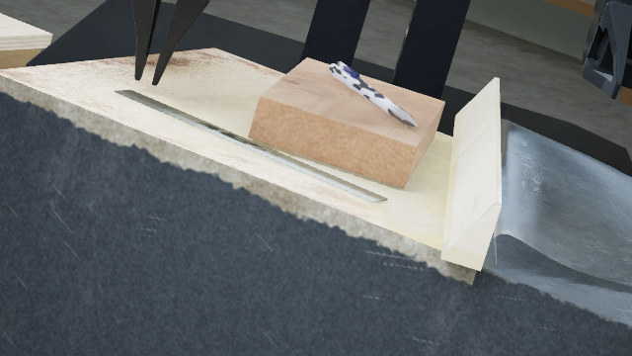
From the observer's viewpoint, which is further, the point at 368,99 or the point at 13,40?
the point at 13,40

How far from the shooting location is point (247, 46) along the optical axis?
227.3 centimetres

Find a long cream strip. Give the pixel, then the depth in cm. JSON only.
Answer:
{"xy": [484, 200], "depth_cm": 124.1}

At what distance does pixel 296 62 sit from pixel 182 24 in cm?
88.7

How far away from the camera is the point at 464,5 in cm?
204.4

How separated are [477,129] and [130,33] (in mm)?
735

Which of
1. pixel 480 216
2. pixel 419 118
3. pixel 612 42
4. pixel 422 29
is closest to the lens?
pixel 480 216

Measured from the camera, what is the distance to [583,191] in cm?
141.7

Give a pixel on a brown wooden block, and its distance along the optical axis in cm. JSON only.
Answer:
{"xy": [387, 147], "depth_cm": 134.6}

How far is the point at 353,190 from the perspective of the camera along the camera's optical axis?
4.286 feet

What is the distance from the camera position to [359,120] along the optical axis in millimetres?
1371

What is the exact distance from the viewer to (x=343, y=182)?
1319mm

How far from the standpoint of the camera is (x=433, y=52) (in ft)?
6.746

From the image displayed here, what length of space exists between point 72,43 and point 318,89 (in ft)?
2.087

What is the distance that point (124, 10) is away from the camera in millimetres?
2272

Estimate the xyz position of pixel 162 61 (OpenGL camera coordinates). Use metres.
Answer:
(-0.103, 0.078, -1.401)

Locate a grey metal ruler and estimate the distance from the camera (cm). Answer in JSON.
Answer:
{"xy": [281, 159], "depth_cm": 133.1}

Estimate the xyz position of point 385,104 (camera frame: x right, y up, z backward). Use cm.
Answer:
(4.7, 5.0, -142.0)

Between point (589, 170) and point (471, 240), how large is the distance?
0.988 feet
